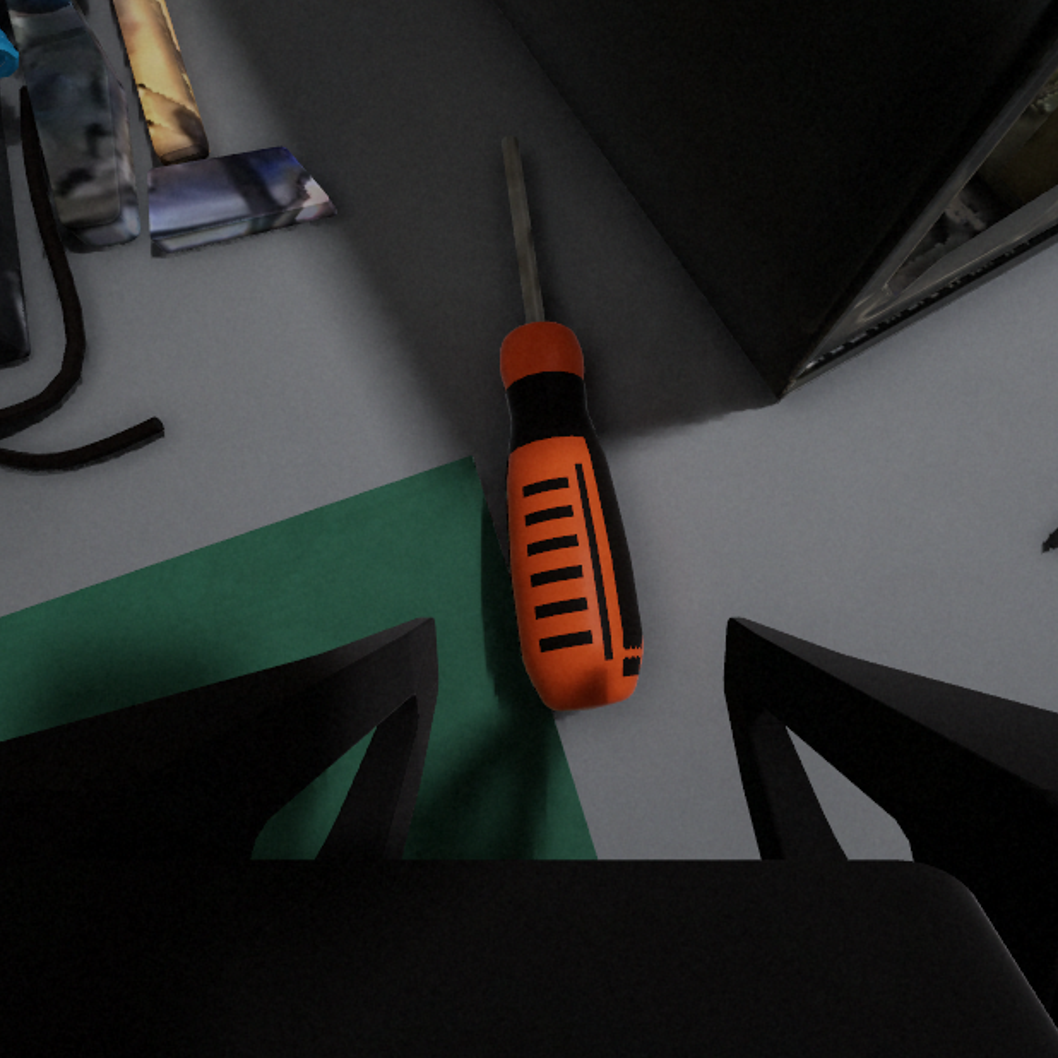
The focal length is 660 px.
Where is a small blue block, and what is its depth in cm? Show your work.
Pixel: (264, 177)
Opposite edges: (149, 213), (311, 177)
Size in the image = √((311 - 149)² + (213 - 177)²) = 166 px
Real size ≈ 5.2 cm
Depth = focal length · real size / size in the image = 660 · 5.2 / 166 = 20.7 cm
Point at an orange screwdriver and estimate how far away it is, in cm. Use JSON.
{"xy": [572, 572], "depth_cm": 15.6}
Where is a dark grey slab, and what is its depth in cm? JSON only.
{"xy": [69, 91], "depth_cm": 22.4}
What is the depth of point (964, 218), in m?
0.213
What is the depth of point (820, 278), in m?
0.153
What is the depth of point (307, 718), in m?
0.066
